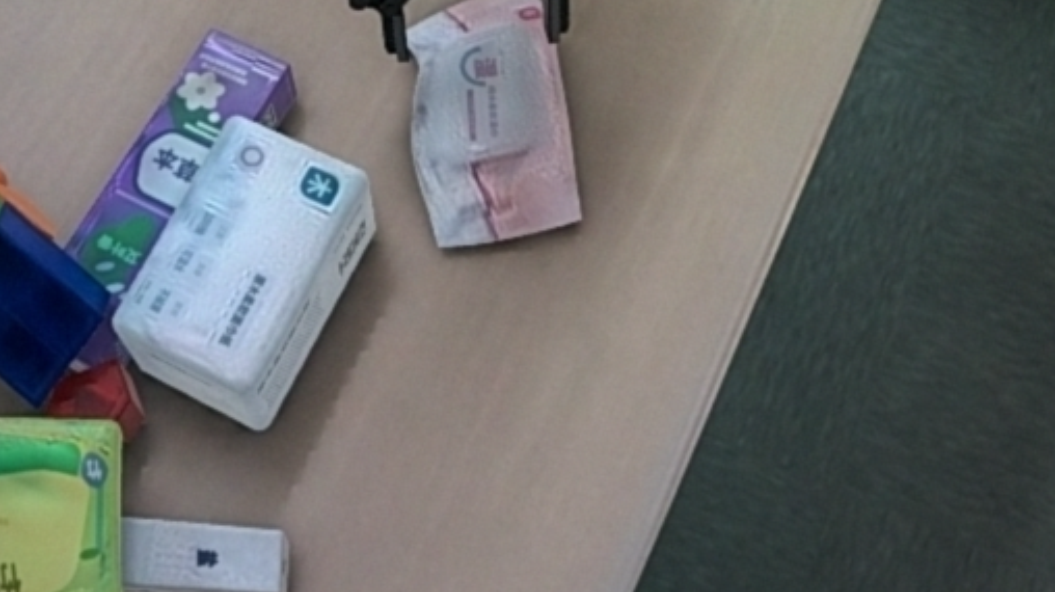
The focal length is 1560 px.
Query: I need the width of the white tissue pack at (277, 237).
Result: 112 mm
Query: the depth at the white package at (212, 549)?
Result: 846 mm
